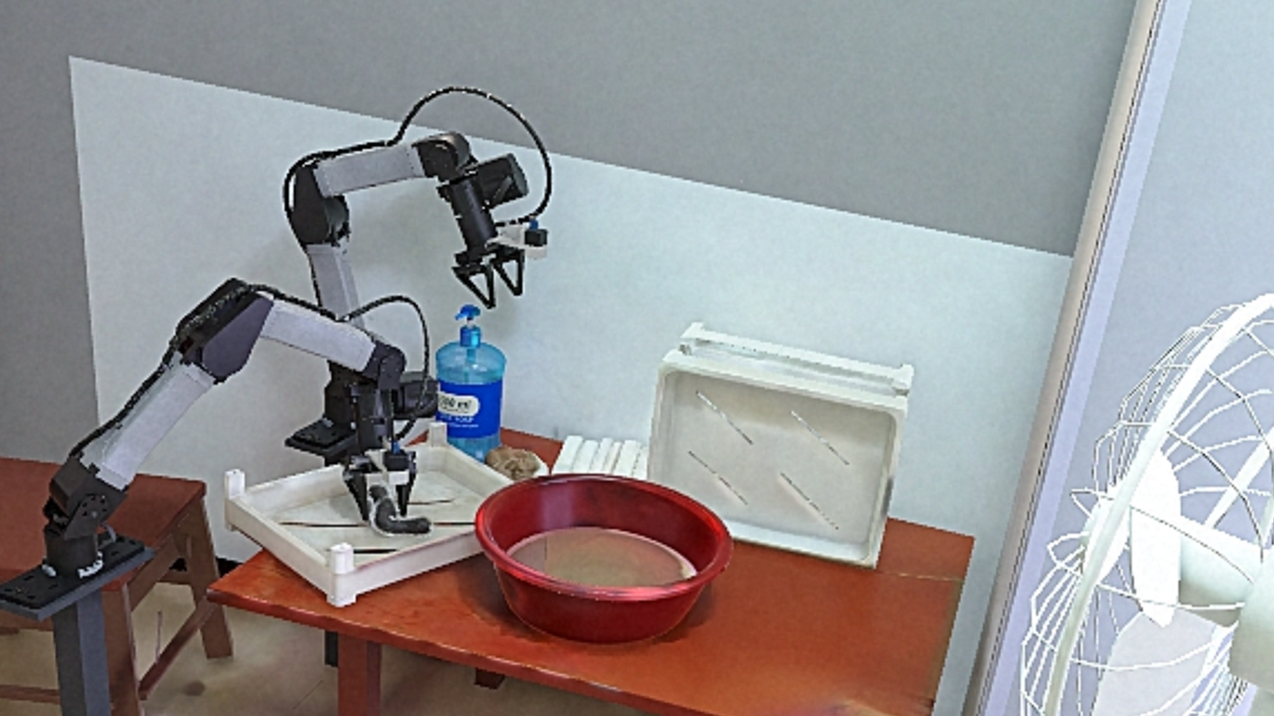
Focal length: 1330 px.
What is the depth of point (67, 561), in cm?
179.0
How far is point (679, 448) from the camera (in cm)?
220.8
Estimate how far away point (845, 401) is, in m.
2.085
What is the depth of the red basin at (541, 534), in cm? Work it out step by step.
Physical size ≈ 33.2 cm
Opposite edges: (491, 559), (728, 559)
Size in the image = 728 − 491 = 237 px
Depth = focal length × physical size ÷ size in the image = 1330 × 33.2 ÷ 237 = 186.3 cm
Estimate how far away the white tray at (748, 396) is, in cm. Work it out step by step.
Physical size ≈ 40.1 cm
Opposite edges: (651, 435), (893, 485)
Size in the image = √((893 − 651)² + (485 − 435)²) = 247 px
Depth = focal length × physical size ÷ size in the image = 1330 × 40.1 ÷ 247 = 215.9 cm
